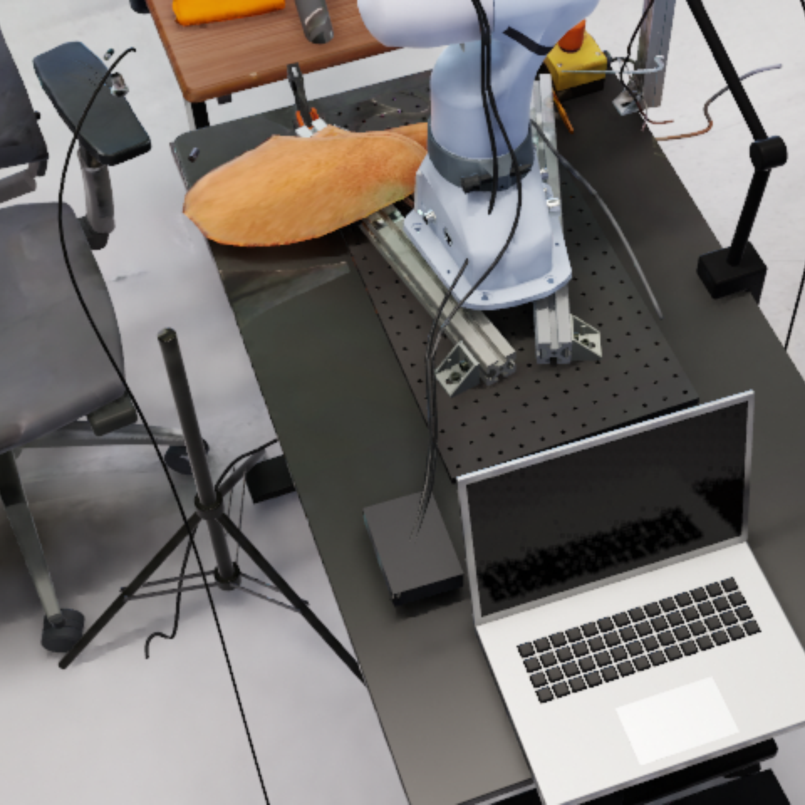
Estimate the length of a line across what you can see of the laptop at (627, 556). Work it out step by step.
Actual size ~ 33.6 cm
Endpoints: (592, 437), (689, 766)
Apparent size = sqrt((689 - 592)**2 + (766 - 437)**2) = 343 px
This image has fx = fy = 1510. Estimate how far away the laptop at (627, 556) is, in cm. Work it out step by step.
Distance from the camera = focal length * actual size / apparent size = 1510 * 33.6 / 343 = 147.9 cm
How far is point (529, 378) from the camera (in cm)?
175.3
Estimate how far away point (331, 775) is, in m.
2.251
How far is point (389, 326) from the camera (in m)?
1.802
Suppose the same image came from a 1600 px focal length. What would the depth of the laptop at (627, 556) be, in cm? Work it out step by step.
Distance from the camera = focal length * actual size / apparent size = 1600 * 33.6 / 343 = 156.7 cm
